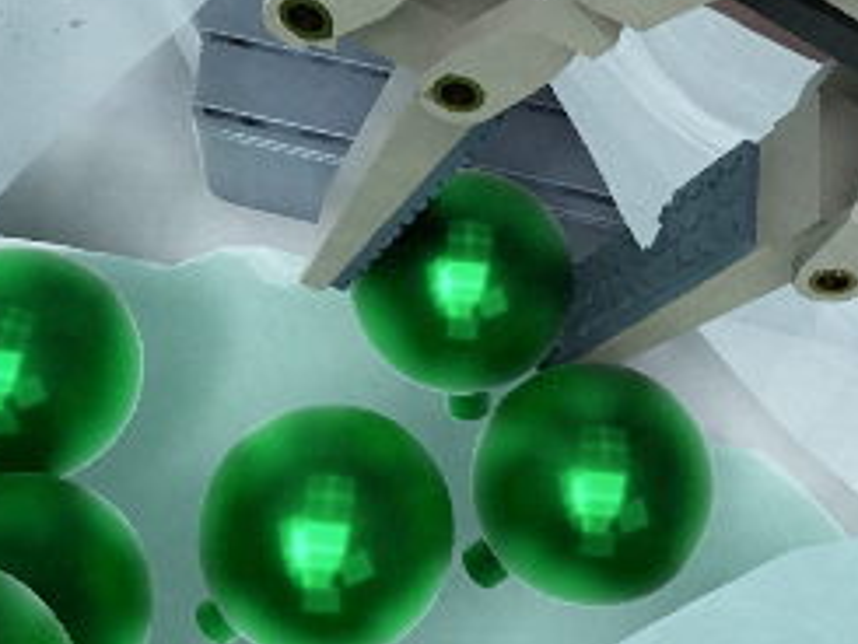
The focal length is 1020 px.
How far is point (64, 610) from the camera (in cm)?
13.0
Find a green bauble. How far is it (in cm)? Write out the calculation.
Position in the image: (446, 320)
Edge pixels: (396, 374), (549, 209)
Size in the image = sqrt((549 - 396)^2 + (374 - 209)^2) = 225 px
Physical size ≈ 3.7 cm
Depth = focal length * physical size / size in the image = 1020 * 3.7 / 225 = 16.8 cm
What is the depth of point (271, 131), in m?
0.186
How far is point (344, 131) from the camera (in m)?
0.188
